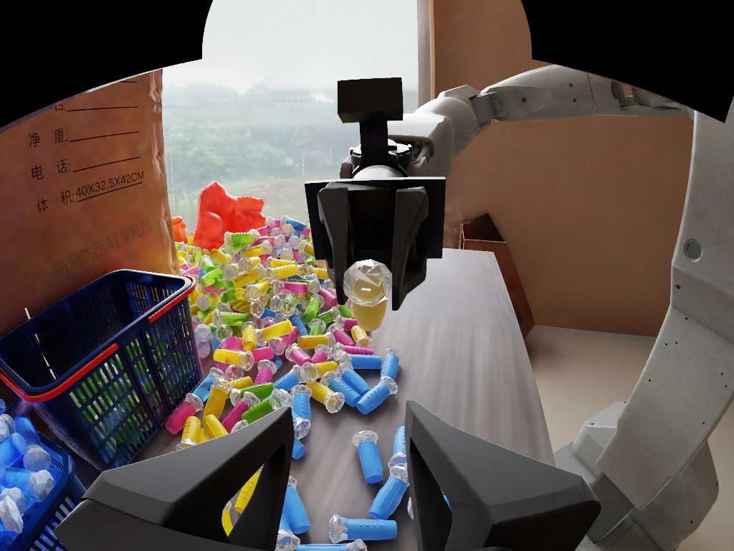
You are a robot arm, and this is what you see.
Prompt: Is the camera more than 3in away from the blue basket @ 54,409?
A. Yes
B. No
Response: A.

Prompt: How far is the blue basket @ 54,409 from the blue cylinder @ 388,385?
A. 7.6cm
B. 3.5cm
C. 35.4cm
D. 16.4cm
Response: C.

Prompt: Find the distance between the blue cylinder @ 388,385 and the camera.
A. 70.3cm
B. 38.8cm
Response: B.

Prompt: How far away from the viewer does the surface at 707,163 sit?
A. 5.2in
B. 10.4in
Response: B.

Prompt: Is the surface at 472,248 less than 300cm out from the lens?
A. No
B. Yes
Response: B.

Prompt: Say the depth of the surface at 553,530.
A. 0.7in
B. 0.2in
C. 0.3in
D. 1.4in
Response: D.

